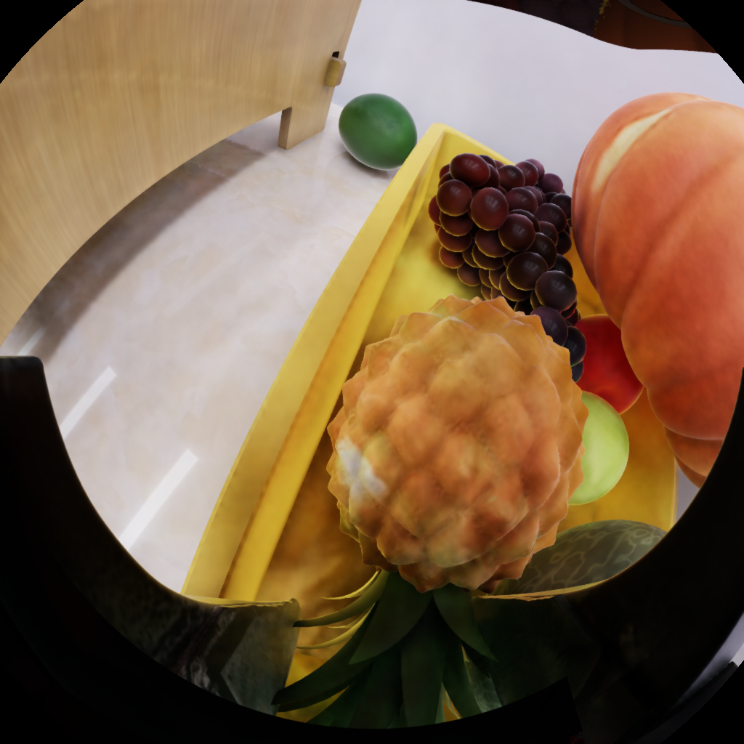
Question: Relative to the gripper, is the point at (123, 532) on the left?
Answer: Yes.

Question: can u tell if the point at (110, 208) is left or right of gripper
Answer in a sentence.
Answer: For alignment with the point at (110, 208), the direction of travel is left.

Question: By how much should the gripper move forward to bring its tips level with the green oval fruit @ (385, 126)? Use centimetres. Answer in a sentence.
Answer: The green oval fruit @ (385, 126) lies ahead of the gripper tips, along the gripper axis, by 12.2 centimetres.

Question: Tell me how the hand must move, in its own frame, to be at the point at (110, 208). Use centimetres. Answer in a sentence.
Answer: In the end effector's frame, the offset from the fingertips to the point at (110, 208) is 13.4 centimetres to the left, 15.7 centimetres up and 2.9 centimetres forward.

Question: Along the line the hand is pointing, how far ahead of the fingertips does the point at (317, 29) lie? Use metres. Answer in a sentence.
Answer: Only counting the approach direction, the point at (317, 29) is forward of the fingertip plane by 0.063 metres.

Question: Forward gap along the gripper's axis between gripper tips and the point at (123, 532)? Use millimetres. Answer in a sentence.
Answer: Looking down the gripper's axis, the fingertips are behind the point at (123, 532) by 17 millimetres.

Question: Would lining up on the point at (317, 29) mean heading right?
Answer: No.

